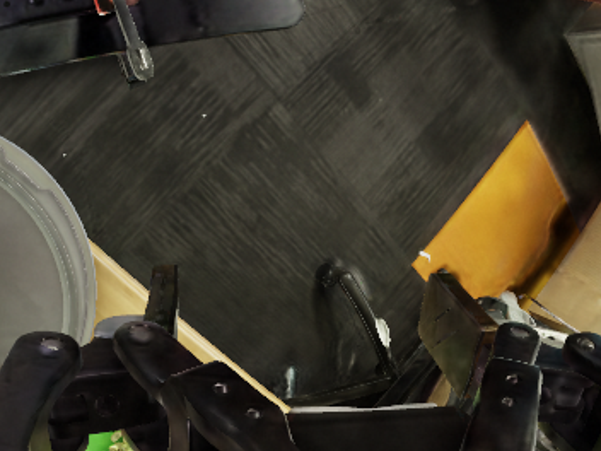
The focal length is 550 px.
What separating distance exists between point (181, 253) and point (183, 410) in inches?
48.49

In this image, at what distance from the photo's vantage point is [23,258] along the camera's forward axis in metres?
0.45

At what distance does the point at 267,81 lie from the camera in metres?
1.30

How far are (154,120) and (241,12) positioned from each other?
0.77m

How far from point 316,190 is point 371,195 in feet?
0.55

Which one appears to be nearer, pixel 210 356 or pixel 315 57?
pixel 210 356

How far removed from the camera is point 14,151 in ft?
1.38

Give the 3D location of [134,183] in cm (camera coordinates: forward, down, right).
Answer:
(121.4, -9.6, -37.8)

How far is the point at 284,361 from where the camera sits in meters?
1.47

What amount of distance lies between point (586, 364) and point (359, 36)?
4.512 ft

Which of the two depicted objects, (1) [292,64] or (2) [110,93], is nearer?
(2) [110,93]

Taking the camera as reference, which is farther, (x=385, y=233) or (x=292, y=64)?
(x=385, y=233)

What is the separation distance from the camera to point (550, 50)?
1701 millimetres

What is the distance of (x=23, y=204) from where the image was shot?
43.9 centimetres

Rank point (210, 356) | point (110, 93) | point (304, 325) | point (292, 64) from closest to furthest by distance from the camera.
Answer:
point (210, 356) < point (110, 93) < point (292, 64) < point (304, 325)

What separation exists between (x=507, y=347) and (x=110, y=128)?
117.4 centimetres

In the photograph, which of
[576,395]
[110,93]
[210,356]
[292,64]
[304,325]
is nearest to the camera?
[576,395]

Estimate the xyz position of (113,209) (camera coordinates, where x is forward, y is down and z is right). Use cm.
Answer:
(120.4, -3.7, -42.4)

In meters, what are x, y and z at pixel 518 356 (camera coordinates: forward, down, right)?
(0.117, 0.029, 0.050)

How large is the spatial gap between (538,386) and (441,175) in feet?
5.04

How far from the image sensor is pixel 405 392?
42.62 inches

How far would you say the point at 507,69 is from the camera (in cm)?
162.7

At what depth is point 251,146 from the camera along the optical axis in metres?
1.32
